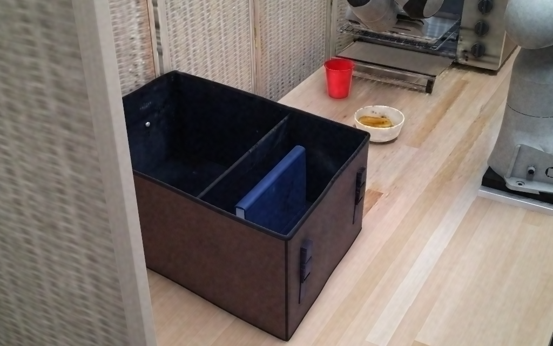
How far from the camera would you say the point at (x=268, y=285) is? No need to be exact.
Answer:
1.0 m
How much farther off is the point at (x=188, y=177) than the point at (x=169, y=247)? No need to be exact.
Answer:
0.3 m
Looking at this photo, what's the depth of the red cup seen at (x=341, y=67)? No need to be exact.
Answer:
1.8 m
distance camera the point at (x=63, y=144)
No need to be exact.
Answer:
0.6 m
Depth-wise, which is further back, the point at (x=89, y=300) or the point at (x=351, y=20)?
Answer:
the point at (x=351, y=20)
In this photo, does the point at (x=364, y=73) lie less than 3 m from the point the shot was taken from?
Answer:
yes
